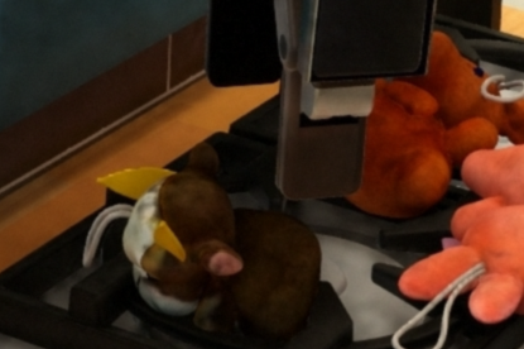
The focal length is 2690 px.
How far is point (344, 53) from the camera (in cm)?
65.8
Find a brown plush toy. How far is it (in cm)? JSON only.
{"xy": [279, 276], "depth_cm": 75.2}
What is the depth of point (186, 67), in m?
0.978
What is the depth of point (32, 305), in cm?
76.6
